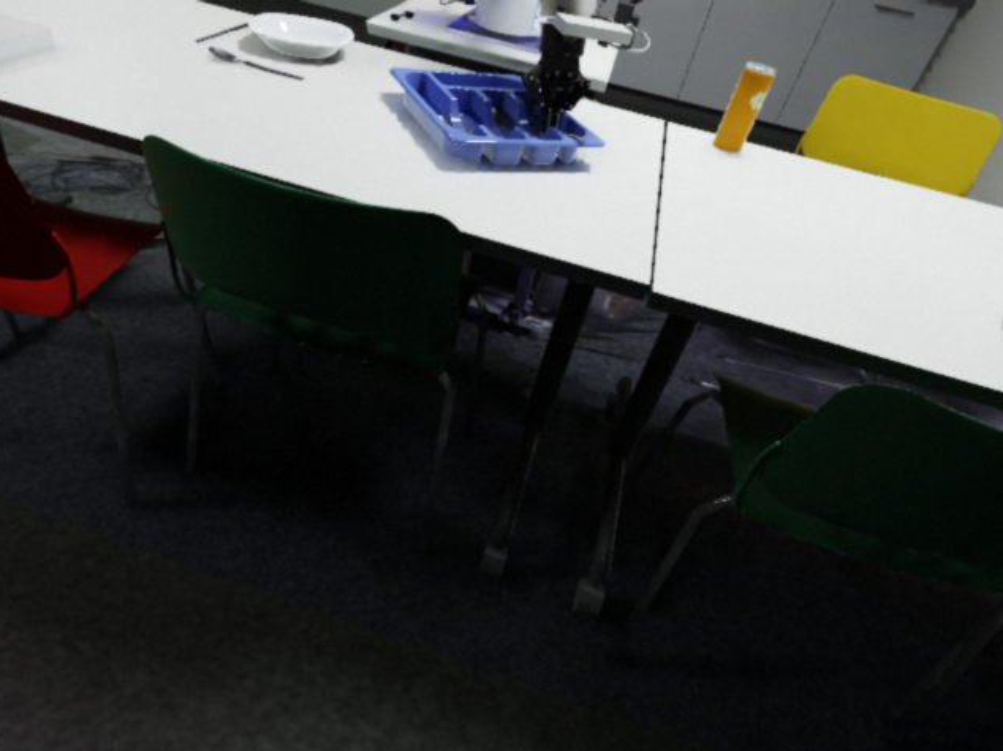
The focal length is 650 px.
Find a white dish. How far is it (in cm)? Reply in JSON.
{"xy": [295, 30], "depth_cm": 141.9}
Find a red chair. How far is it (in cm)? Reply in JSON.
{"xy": [8, 236], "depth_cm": 92.9}
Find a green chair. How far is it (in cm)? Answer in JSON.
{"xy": [355, 279], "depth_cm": 92.0}
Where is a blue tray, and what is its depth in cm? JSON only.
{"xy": [456, 98], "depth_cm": 114.7}
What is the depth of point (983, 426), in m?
0.673
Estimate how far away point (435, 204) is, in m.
0.919
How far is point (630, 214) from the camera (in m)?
1.002
